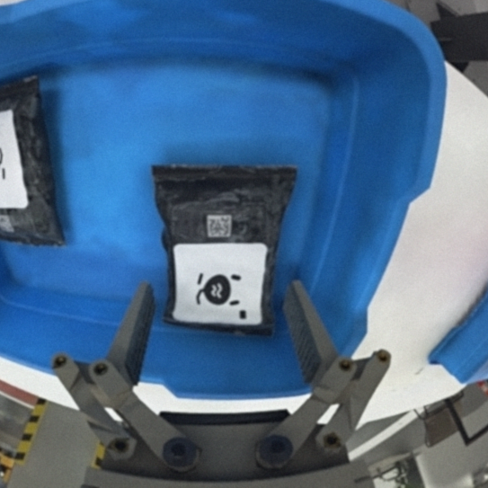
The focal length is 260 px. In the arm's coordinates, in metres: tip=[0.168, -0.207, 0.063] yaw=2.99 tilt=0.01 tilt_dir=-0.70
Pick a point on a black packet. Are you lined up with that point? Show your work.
Black packet: pixel (243, 235)
Where the gripper would land: (220, 272)
Gap right in the image ≈ 0.013 m
Gap up in the image ≈ 0.027 m
Image right, in the arm's axes = (cos(yaw), sin(yaw)) = (cos(2.99), sin(2.99)) = (-0.989, 0.151)
Image up, in the arm's axes = (-sin(yaw), cos(yaw)) = (-0.151, -0.989)
Move = gap right × image right + gap up × image up = 0.013 × (-0.989, 0.151) + 0.027 × (-0.151, -0.989) = (-0.017, -0.025) m
Target = tip + move = (0.168, -0.207) + (-0.017, -0.025) = (0.151, -0.232) m
Length of the move = √((-0.017)² + (-0.025)²) = 0.030 m
Lined up (within 0.02 m)? 0.030 ≥ 0.02, so no
